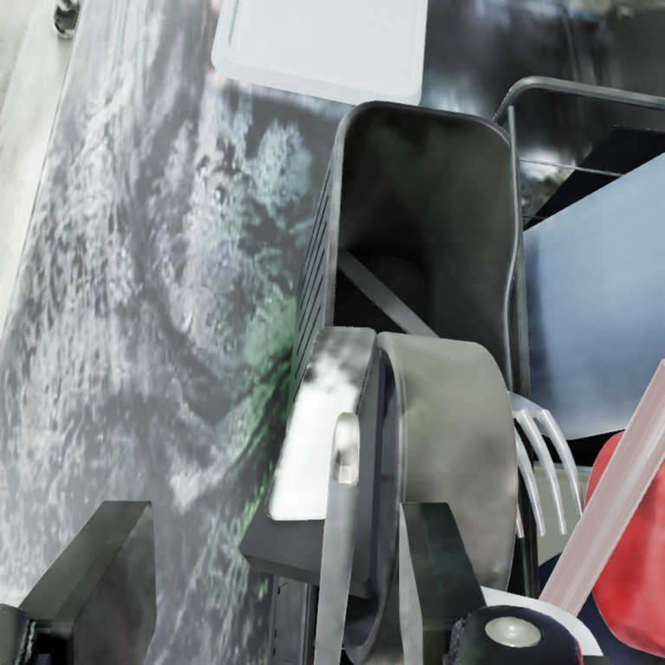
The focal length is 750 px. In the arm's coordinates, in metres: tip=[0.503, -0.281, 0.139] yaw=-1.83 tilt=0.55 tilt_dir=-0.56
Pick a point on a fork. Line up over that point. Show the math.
Fork: at (528, 409)
Where the gripper would land: (218, 607)
Error right in the image ~ 0.074 m
Error up in the image ~ 0.046 m
Image right, in the arm's axes = (cos(yaw), sin(yaw)) = (cos(-1.83), sin(-1.83)) = (-0.256, -0.967)
Image up, in the arm's axes = (-sin(yaw), cos(yaw)) = (0.967, -0.256)
Move = error right * image right + error up * image up = 0.074 * (-0.256, -0.967) + 0.046 * (0.967, -0.256) = (0.026, -0.083) m
Goal = tip + move = (0.503, -0.281) + (0.026, -0.083) = (0.529, -0.364) m
Distance to move = sqrt(0.026**2 + (-0.083)**2) = 0.087 m
Lined up already (within 0.02 m)? 0.087 >= 0.02, so no
